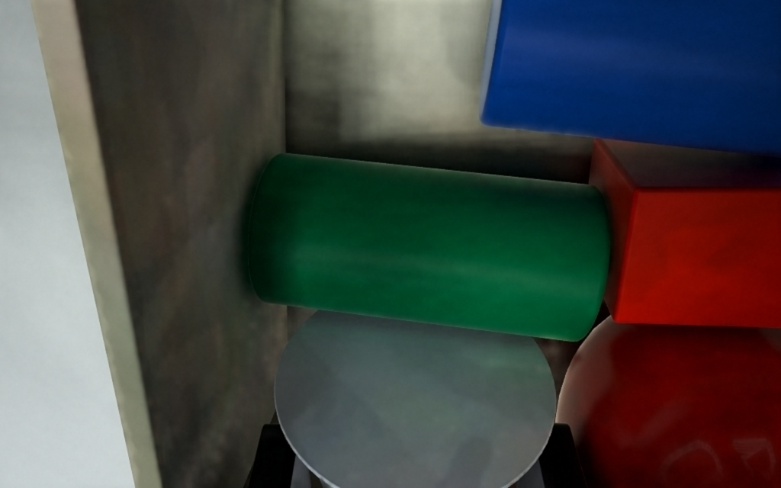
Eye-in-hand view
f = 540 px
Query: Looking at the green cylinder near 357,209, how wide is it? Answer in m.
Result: approximately 0.028m
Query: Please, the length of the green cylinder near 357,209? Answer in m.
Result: approximately 0.059m
